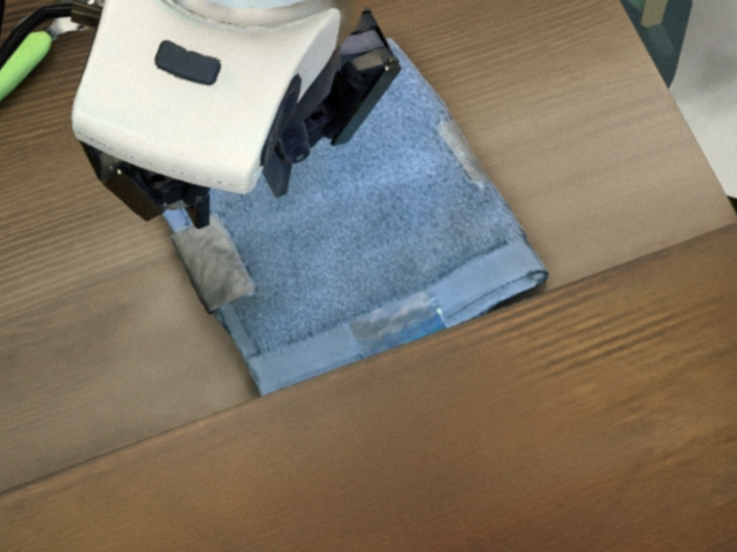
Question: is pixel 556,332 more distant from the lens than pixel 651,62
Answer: No

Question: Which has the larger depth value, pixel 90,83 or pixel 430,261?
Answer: Pixel 430,261

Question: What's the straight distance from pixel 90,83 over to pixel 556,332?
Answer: 232 mm

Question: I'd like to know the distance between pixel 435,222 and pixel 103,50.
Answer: 312 mm

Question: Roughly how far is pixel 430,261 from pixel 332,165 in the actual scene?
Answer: 74 mm

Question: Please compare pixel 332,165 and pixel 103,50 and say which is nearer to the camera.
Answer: Pixel 103,50

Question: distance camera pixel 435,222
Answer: 725 mm

